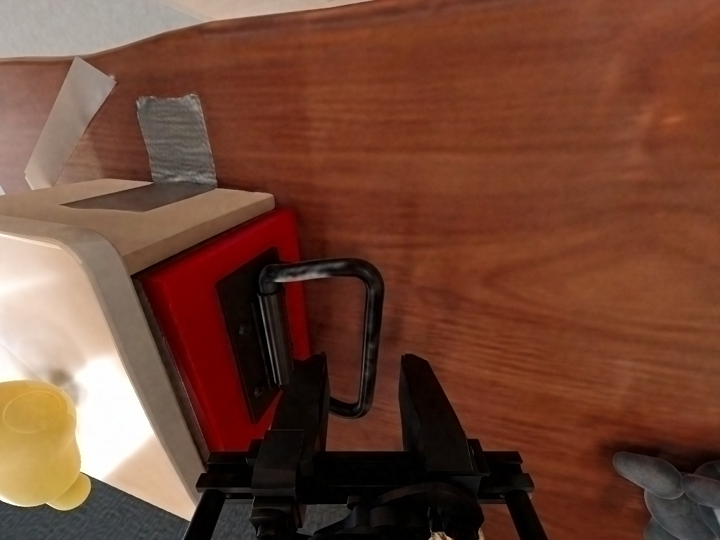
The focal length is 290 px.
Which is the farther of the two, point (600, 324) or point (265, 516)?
point (600, 324)

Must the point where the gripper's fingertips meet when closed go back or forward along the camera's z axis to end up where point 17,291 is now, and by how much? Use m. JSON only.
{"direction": "back", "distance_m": 0.038}

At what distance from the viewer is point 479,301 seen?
0.512 feet

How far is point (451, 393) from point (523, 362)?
50 mm

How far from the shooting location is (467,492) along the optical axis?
3.20 inches

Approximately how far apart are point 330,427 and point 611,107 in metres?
0.266

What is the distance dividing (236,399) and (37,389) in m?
0.068

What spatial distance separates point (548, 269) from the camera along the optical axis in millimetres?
138

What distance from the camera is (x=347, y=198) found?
0.503 ft

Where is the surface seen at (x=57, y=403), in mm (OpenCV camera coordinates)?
(-98, 43, 94)

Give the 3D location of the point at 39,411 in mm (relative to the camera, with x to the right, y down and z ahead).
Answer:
(-99, 44, 90)

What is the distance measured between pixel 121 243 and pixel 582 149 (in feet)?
0.567

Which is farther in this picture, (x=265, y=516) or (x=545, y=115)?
(x=545, y=115)

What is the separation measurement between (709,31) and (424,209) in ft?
0.344

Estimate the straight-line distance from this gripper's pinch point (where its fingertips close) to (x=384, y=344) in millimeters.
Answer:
61

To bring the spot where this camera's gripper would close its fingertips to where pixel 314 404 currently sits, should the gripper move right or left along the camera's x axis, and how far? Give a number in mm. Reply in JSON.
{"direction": "left", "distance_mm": 17}

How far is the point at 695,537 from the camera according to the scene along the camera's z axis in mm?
146

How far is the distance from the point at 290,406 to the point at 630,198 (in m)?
0.153

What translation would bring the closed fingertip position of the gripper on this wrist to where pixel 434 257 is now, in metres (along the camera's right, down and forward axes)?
(0.037, -0.051, 0.024)

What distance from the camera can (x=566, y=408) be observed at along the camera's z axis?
0.169 m

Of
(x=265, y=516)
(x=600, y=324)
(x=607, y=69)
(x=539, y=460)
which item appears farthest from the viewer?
(x=539, y=460)

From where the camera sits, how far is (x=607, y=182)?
0.383ft

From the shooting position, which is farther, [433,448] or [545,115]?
[545,115]

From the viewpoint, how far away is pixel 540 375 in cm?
16.4

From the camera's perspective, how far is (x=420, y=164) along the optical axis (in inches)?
5.32

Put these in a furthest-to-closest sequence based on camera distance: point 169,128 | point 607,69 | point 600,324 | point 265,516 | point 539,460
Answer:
point 539,460 → point 169,128 → point 600,324 → point 607,69 → point 265,516

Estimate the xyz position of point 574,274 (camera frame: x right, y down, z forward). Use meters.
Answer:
(0.100, 0.002, 0.136)
